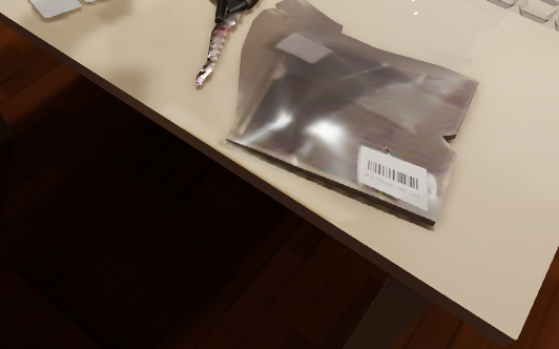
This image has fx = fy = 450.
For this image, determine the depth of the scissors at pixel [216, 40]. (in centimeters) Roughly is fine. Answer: 45 cm
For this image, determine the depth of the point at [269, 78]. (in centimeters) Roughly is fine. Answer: 42 cm
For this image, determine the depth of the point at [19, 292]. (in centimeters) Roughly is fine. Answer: 101 cm
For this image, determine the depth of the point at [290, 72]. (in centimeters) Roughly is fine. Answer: 42 cm
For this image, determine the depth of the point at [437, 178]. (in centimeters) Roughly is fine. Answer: 37 cm
